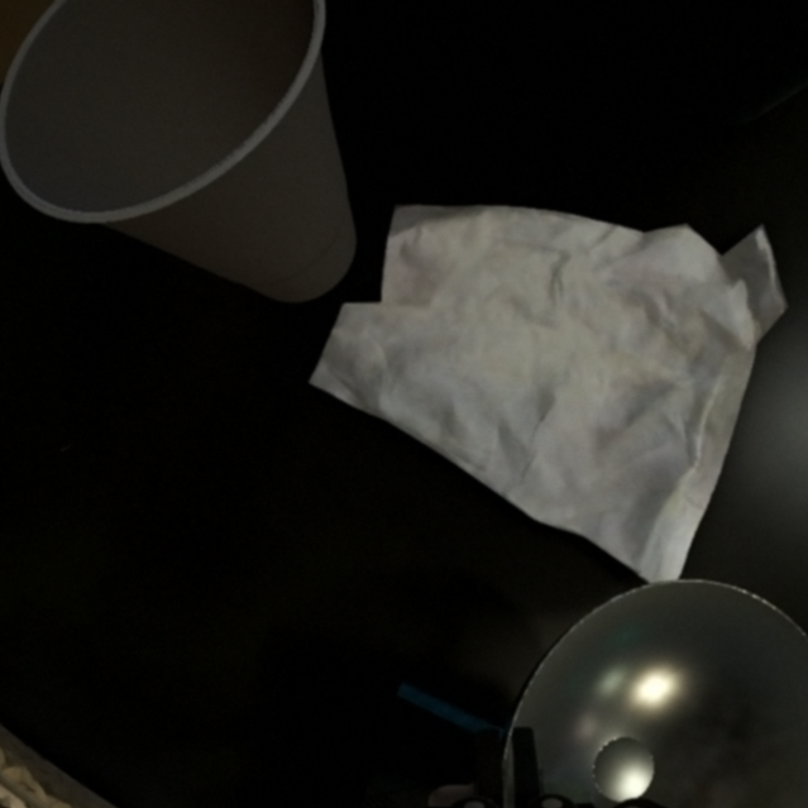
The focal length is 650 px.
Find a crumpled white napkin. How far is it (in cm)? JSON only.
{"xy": [476, 305], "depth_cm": 29.9}
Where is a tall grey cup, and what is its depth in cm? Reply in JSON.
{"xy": [108, 132], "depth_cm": 17.7}
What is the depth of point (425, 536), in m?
0.306
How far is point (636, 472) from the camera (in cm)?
29.6
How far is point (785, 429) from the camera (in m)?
0.307
